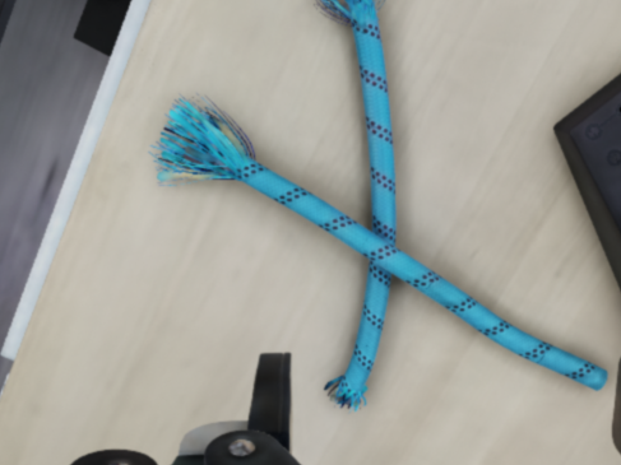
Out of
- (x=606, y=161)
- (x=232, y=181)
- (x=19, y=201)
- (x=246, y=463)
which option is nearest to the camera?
(x=246, y=463)

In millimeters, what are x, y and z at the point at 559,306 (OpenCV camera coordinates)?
(136, 41, 403)

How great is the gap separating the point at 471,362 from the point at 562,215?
0.318 ft

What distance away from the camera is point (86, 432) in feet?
1.454

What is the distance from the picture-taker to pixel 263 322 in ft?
1.362

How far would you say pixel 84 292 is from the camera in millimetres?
415

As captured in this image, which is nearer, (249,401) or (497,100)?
(497,100)

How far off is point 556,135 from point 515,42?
2.05 inches

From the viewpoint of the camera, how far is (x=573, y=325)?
406 millimetres

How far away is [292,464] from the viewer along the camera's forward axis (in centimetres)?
10.8

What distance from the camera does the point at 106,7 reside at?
1098mm

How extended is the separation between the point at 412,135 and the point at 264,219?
0.092 meters

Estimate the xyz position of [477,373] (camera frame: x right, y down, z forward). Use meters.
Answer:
(0.095, 0.081, 0.417)

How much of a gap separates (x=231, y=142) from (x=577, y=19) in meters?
0.181

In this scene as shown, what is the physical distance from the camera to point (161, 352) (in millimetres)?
424

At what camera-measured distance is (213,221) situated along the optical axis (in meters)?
0.399

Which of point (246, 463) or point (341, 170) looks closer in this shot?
point (246, 463)

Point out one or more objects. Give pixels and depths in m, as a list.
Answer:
- blue rope (225, 156): 0.367 m
